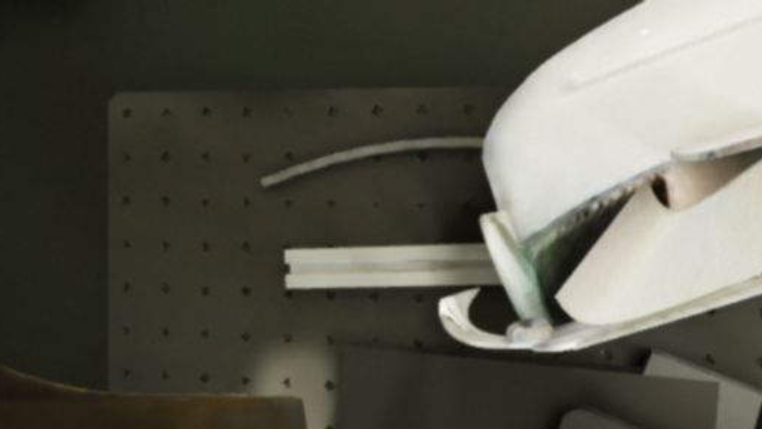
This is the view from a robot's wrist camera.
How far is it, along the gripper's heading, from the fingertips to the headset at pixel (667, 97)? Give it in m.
0.161 m
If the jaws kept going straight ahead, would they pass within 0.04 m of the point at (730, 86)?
no
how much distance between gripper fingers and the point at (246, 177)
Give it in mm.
334 mm
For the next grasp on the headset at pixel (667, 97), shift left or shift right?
right
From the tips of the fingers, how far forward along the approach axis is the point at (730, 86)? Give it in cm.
16.0 cm
